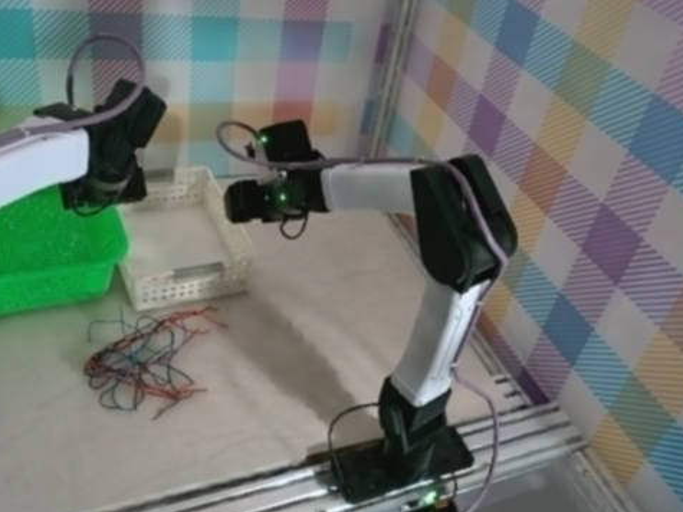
> How far from the camera would you say the white plastic basket located at (x=170, y=259) is, in mm?
Around 1222 mm
> How far from the camera would you say the surface at (x=148, y=479) is, in mm?
Around 890 mm
> How far from the camera would you say the surface at (x=252, y=154) is, in mm?
Around 1033 mm
> How far from the camera would you say the surface at (x=549, y=338) is, in mm?
Around 1109 mm
> How far from the camera would you say the surface at (x=353, y=52) is, in mm?
Around 1413 mm
